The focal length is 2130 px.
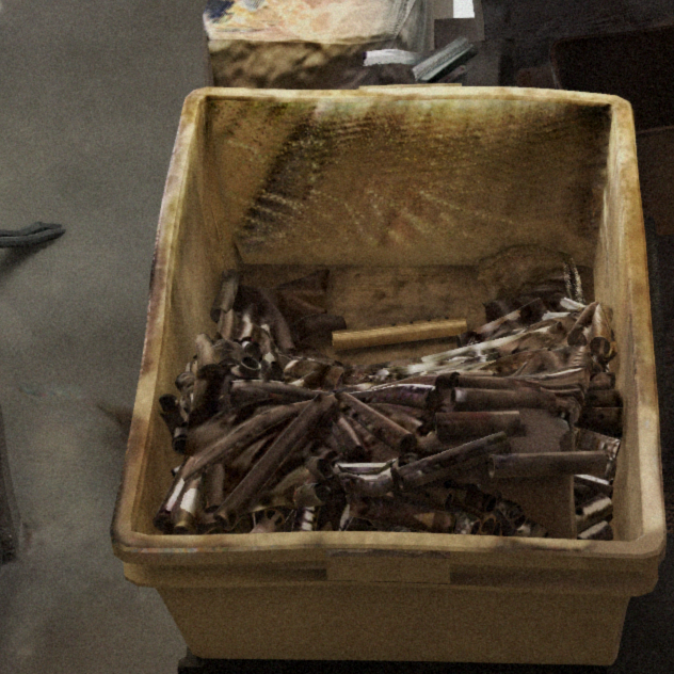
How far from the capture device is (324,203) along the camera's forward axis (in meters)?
1.687

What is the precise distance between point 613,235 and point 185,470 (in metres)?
0.401

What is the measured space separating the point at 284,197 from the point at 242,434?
35.2 centimetres

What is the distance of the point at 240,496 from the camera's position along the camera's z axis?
134.2 cm

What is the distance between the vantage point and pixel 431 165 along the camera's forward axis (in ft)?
5.445

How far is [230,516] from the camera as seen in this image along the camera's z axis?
133.5 cm

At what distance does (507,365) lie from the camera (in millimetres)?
1518

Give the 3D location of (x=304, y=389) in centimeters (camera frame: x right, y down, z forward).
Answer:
(-2.2, 3.5, 140.9)

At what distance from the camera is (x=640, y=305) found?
1457 mm

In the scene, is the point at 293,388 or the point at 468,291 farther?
the point at 468,291

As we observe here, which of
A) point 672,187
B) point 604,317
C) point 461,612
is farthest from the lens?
point 672,187

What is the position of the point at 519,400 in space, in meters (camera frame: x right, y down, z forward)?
(0.119, 0.041, 1.380)

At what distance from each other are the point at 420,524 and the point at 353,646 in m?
0.137

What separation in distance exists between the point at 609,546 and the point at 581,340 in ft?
0.888

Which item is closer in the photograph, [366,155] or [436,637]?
[436,637]

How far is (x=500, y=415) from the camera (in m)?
1.354

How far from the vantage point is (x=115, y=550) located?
52.02 inches
